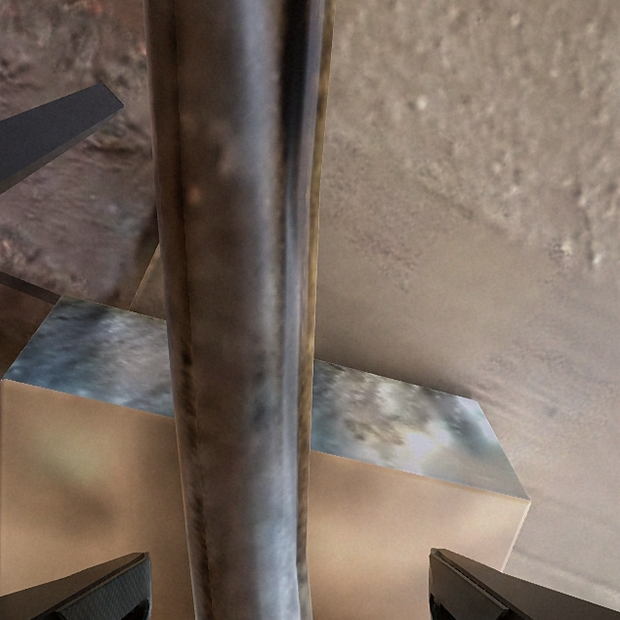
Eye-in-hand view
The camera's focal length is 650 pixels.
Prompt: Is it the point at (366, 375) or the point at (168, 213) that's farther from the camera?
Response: point at (366, 375)

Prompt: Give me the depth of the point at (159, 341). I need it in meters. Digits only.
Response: 0.184

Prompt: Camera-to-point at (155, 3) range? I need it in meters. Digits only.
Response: 0.107

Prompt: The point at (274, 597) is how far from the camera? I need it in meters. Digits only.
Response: 0.154

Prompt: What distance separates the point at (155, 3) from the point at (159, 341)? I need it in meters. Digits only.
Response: 0.098

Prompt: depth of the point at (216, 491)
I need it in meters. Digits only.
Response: 0.143

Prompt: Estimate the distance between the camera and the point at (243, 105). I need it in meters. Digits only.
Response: 0.109

